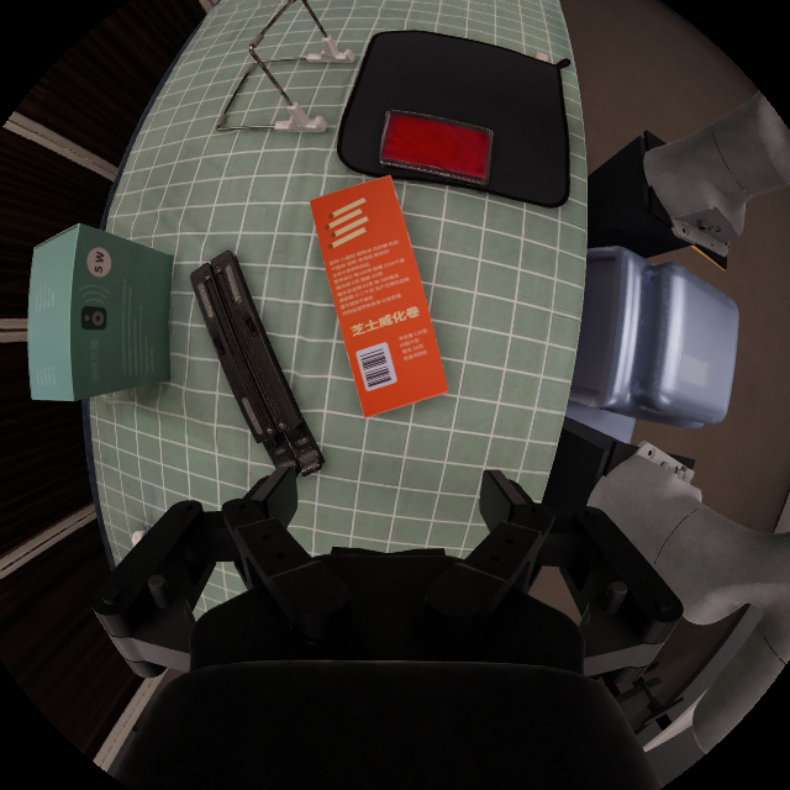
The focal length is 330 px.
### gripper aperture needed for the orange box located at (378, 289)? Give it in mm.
approx. 81 mm

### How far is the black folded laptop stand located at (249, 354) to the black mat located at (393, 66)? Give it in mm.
approx. 428 mm

